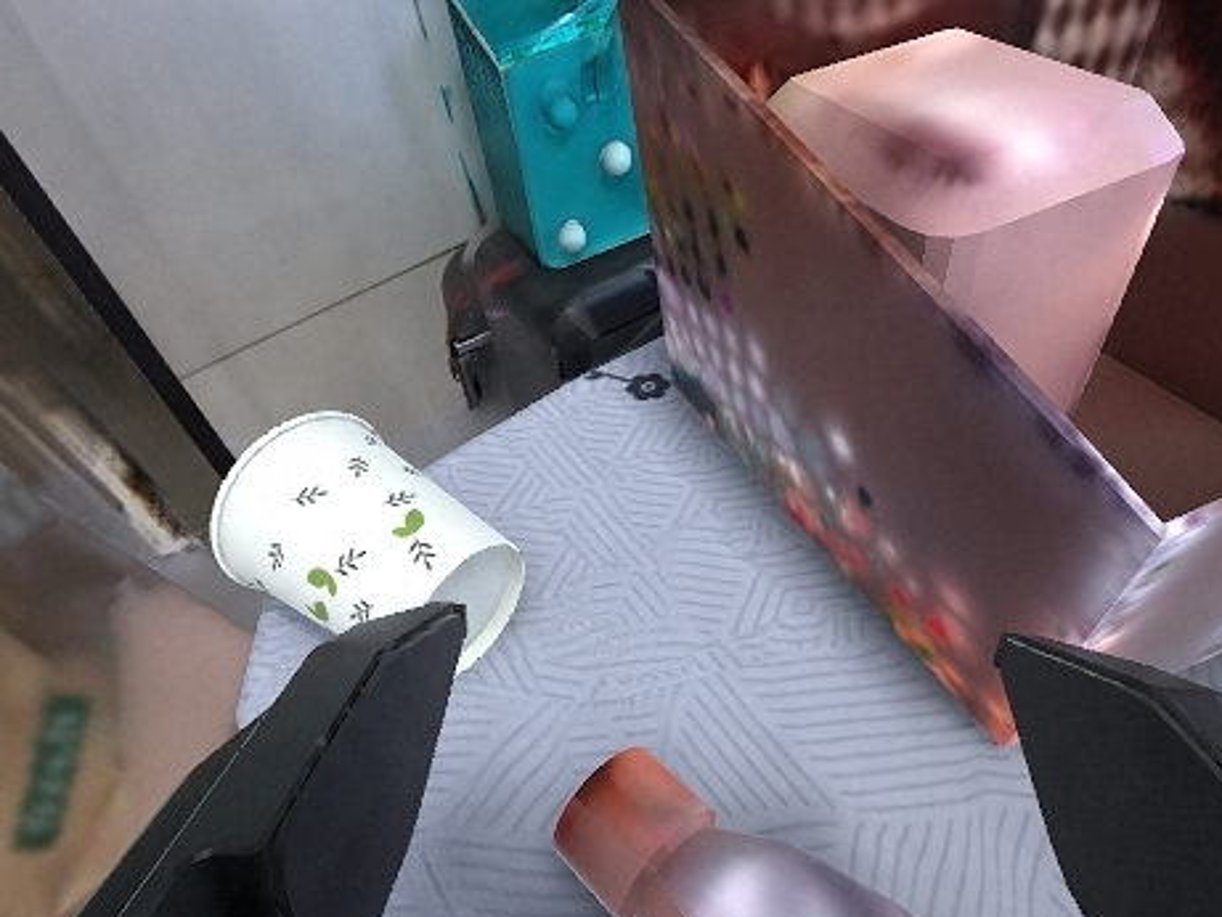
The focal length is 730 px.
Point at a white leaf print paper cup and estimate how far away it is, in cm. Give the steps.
Position in the image: (303, 526)
Edge pixels: (233, 466), (511, 612)
Apparent size = √((511 − 233)² + (612 − 466)²) = 314 px
Actual size ≈ 10.1 cm
Distance = focal length × actual size ÷ apparent size = 730 × 10.1 ÷ 314 = 23.5 cm
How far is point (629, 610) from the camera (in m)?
0.26
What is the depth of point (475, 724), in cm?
23.8
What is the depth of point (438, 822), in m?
0.22
